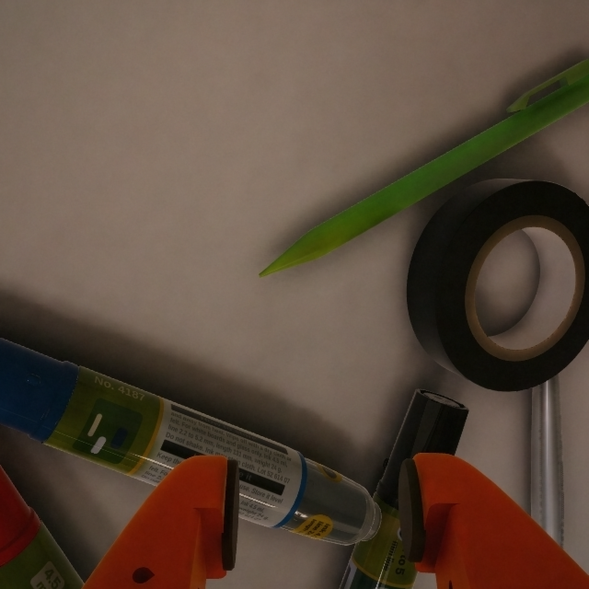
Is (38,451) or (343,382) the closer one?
(38,451)

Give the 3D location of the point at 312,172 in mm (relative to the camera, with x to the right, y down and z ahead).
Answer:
(5, -33, 176)

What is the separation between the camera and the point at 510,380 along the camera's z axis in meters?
0.20

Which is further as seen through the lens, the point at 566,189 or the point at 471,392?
the point at 471,392

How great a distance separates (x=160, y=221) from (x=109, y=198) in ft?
0.04

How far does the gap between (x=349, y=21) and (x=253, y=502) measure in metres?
0.13

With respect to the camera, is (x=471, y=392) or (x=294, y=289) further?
(x=471, y=392)

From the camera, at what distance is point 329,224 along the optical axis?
0.17 meters

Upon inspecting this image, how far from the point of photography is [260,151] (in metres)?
0.17

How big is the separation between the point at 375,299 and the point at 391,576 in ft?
0.27

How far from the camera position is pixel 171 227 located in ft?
0.54

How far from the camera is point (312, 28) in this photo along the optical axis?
0.551ft

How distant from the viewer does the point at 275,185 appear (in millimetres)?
173

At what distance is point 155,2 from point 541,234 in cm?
12.9

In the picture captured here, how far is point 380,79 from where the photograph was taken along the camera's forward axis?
0.18m

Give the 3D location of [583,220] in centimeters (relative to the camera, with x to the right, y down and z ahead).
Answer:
(8.7, -2.2, 19.4)

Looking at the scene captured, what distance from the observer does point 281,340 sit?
0.600 feet
